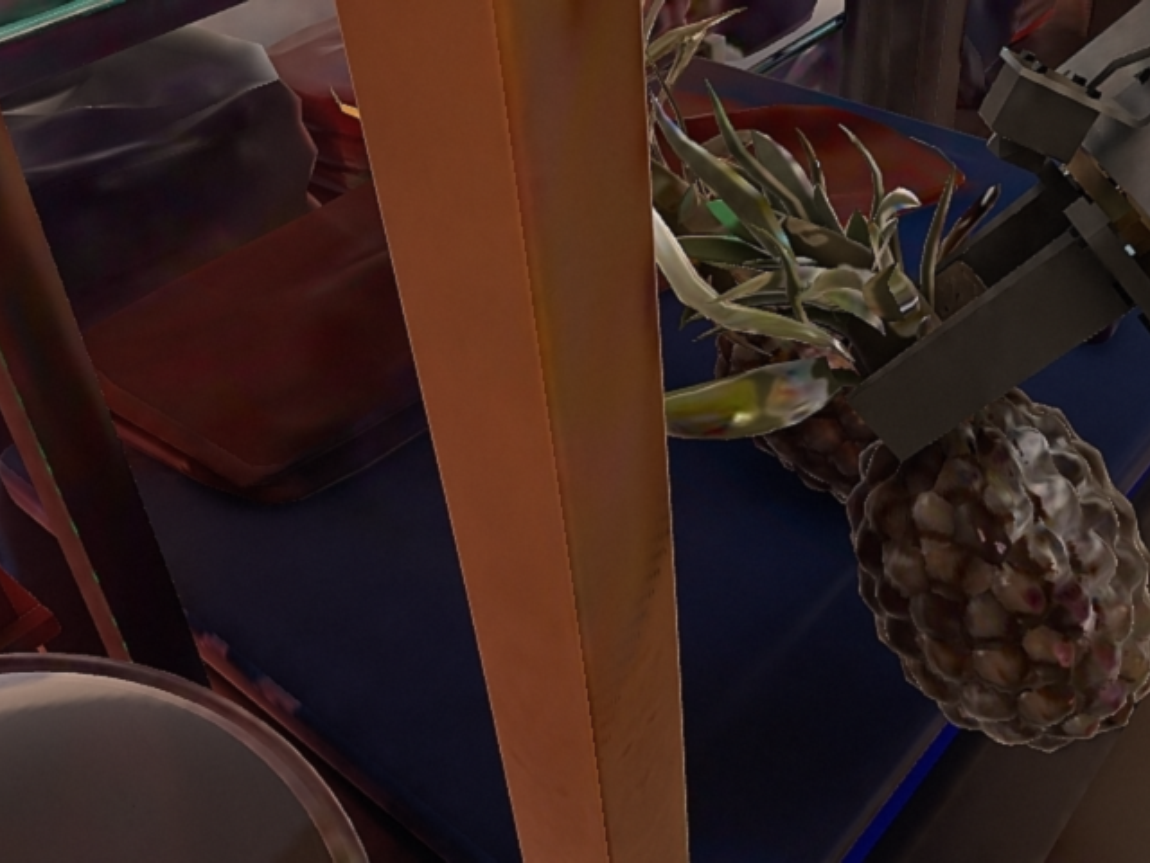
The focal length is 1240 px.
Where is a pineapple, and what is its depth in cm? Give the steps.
Location: (1010, 520)
Edges: (877, 631), (1137, 530)
Apparent span = √((1137 − 877)² + (631 − 530)²) = 279 px
True span ≈ 8.7 cm
Depth = focal length × true span / apparent span = 1240 × 8.7 / 279 = 38.7 cm
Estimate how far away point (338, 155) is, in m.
0.856
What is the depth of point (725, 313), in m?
0.333
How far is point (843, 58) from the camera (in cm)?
122.6
